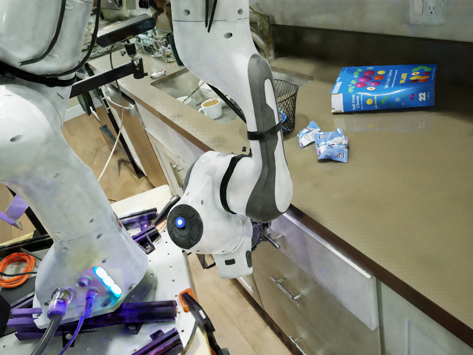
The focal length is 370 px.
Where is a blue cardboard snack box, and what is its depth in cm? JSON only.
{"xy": [372, 94], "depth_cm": 96.3}
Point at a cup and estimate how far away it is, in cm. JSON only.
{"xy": [213, 112], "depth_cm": 164.6}
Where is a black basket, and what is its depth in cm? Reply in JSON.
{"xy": [285, 122], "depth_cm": 106.0}
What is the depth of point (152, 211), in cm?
89.6
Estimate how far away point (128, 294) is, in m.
0.725
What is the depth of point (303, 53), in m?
1.509
